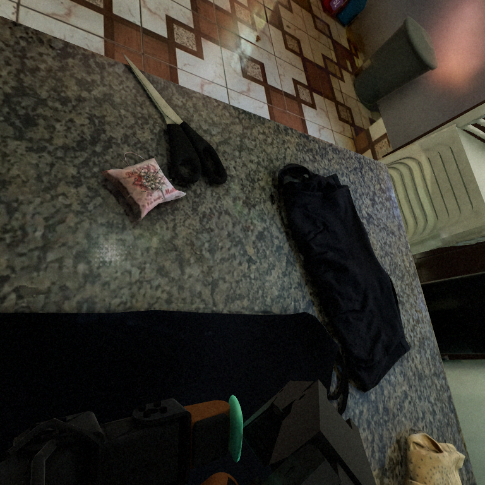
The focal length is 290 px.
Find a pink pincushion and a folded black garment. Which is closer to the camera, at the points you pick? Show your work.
Pink pincushion: pixel (143, 198), depth ≈ 33.2 cm
Folded black garment: pixel (309, 212), depth ≈ 49.7 cm
Comparison: 33.2 < 49.7
Closer to the camera: pink pincushion
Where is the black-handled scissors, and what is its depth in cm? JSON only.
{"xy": [184, 149], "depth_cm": 39.6}
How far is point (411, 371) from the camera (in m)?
0.57
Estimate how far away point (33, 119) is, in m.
0.31
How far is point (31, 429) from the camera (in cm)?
12.5
